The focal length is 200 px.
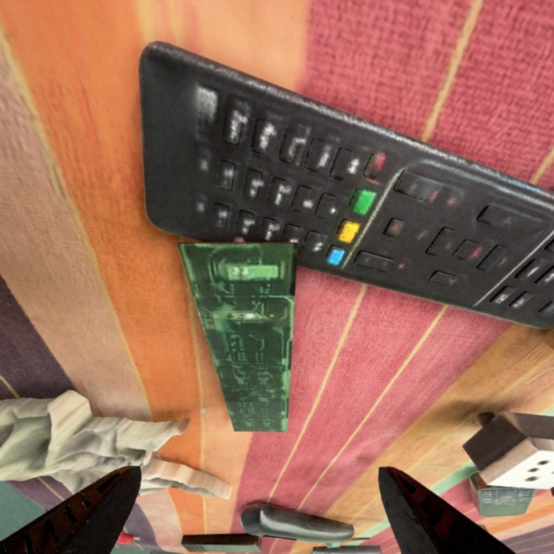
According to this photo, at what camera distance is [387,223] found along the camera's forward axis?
2.56 inches

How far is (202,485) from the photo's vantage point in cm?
18.7

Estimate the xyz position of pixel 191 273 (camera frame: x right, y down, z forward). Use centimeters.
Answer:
(-3.1, -0.1, 7.2)

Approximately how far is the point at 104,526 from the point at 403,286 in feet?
0.375

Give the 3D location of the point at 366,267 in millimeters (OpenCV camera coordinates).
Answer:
(33, -4, 72)

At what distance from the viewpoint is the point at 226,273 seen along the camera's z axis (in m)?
0.072

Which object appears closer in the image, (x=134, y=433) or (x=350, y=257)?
(x=350, y=257)

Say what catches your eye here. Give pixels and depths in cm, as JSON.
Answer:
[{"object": "white wall socket", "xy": [513, 436], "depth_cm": 11.6}, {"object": "green circuit board", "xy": [238, 277], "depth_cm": 7.3}]

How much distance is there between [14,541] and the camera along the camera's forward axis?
42 mm

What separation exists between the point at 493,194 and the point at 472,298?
0.136ft

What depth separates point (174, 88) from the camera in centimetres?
4.8

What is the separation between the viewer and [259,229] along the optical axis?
6.6 cm

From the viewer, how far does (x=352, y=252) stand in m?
0.070

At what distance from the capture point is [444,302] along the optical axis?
0.270ft

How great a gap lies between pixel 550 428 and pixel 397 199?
18.3 cm

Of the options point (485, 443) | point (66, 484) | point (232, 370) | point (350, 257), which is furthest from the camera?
point (66, 484)

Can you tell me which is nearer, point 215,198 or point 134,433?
point 215,198

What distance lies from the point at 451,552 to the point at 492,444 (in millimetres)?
143
